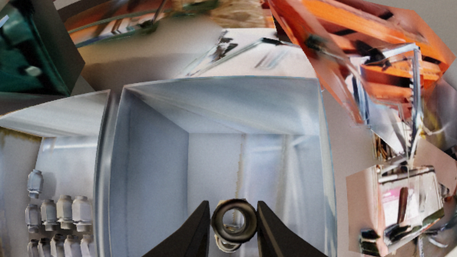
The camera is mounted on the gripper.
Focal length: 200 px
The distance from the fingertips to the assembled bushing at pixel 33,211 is 0.317 meters.
